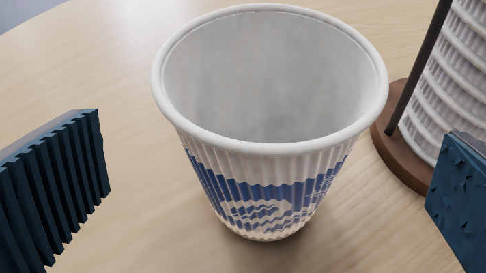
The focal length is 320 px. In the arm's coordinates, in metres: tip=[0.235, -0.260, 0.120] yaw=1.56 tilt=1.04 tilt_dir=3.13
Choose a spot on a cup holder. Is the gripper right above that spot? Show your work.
Cup holder: at (416, 169)
Where the gripper would land: (261, 267)
Offset right in the picture ≈ 0.088 m
Offset up in the picture ≈ 0.057 m
Picture right, in the arm's axes = (cos(yaw), sin(yaw)) = (cos(1.56), sin(1.56)) = (0.011, 1.000)
Picture up, in the arm's axes = (-sin(yaw), cos(yaw)) = (-1.000, 0.011)
Move = offset right · picture right + offset up · picture up = 0.088 · (0.011, 1.000) + 0.057 · (-1.000, 0.011) = (-0.056, 0.089) m
Target = tip + move = (0.235, -0.260) + (-0.056, 0.089) = (0.179, -0.171) m
Length of the move = √((-0.056)² + 0.089²) = 0.105 m
Lined up (within 0.02 m)? 0.105 ≥ 0.02, so no
